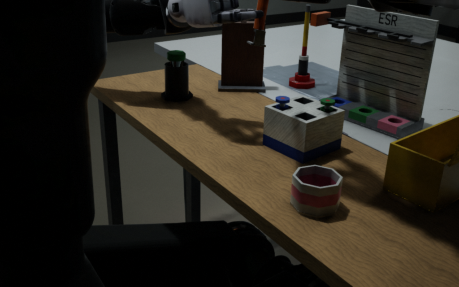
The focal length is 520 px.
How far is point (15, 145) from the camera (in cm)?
57.5
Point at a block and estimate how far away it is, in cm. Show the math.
Location: (299, 137)
Edges: (263, 124), (341, 134)
Span in the image = sqrt((341 - 263)^2 + (134 - 124)^2) = 79 px
Physical span ≈ 12.6 cm
Distance = focal length * physical span / span in the image = 520 * 12.6 / 79 = 82.9 cm
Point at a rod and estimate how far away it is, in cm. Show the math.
Location: (301, 63)
Edges: (302, 75), (308, 4)
Span in the image = sqrt((308 - 302)^2 + (75 - 4)^2) = 71 px
Physical span ≈ 15.0 cm
Distance = focal length * physical span / span in the image = 520 * 15.0 / 71 = 109.9 cm
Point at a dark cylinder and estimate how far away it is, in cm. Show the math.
Location: (175, 87)
Edges: (177, 67), (177, 102)
Span in the image = 102 - 67 = 35 px
Physical span ≈ 6.9 cm
Distance = focal length * physical span / span in the image = 520 * 6.9 / 35 = 102.5 cm
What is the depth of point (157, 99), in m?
1.046
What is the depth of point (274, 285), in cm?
83.5
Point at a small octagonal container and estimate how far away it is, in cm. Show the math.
Location: (307, 186)
Edges: (291, 188), (340, 194)
Span in the image = sqrt((340 - 291)^2 + (194 - 188)^2) = 49 px
Physical span ≈ 6.3 cm
Distance = focal length * physical span / span in the image = 520 * 6.3 / 49 = 66.9 cm
